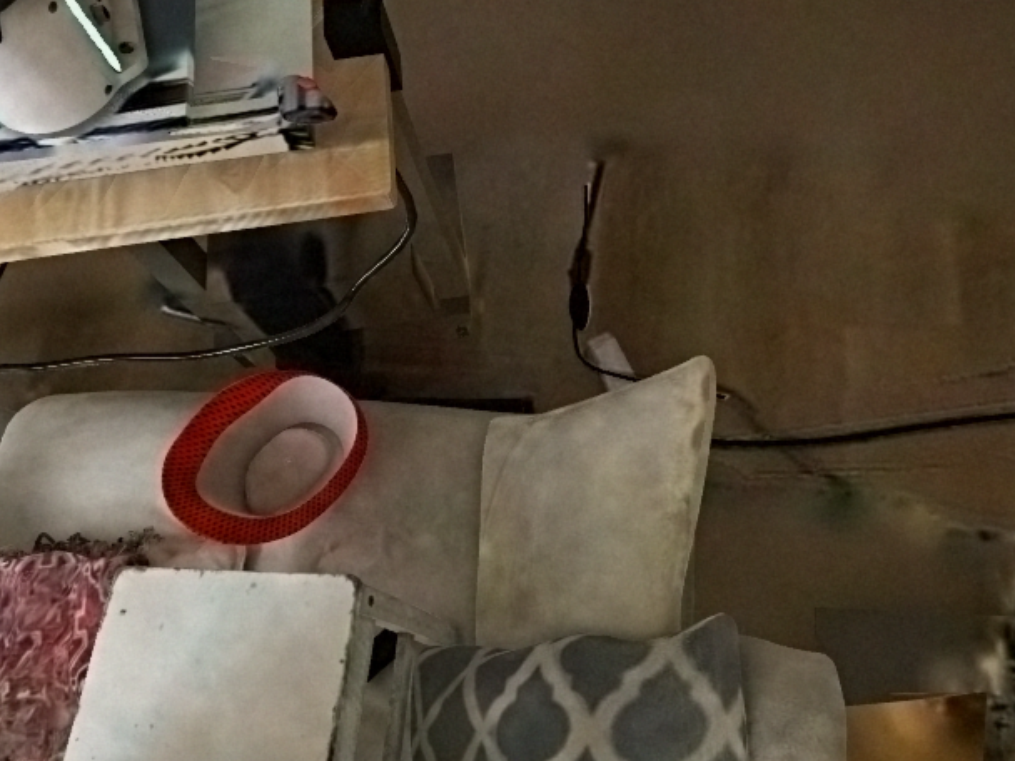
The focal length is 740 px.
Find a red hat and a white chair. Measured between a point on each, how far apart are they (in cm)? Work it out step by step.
Red hat: pixel (209, 489), depth ≈ 93.9 cm
White chair: pixel (266, 660), depth ≈ 68.4 cm
Difference across the image ≈ 23.7 cm
Depth difference = 93.9 - 68.4 = 25.5 cm
Distance = √(difference across the image² + depth difference²) = √(23.7² + 25.5²) = 34.8 cm
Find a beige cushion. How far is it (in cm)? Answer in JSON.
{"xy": [600, 501], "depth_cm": 75.6}
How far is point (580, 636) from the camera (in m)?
0.710
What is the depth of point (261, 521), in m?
0.898
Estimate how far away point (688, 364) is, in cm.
76.0
